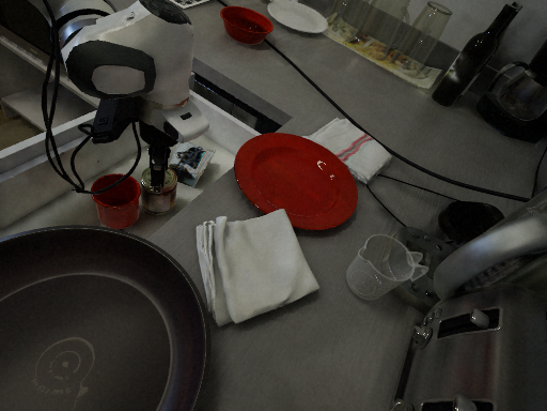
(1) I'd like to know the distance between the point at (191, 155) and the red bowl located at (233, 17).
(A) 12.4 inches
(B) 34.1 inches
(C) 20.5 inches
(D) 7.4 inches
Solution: (C)
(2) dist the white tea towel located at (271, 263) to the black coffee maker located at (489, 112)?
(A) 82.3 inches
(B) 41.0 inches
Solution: (B)
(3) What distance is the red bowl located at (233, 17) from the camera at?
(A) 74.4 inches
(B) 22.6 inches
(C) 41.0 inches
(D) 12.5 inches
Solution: (C)
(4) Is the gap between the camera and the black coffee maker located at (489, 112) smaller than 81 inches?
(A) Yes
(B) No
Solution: (A)
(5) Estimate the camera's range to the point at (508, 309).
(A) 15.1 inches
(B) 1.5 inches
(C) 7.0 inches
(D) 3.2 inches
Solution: (A)
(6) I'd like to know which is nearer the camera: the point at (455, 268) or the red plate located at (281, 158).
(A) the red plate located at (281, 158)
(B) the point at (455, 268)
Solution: (B)
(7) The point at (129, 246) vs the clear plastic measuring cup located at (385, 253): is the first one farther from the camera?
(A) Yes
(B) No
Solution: (B)
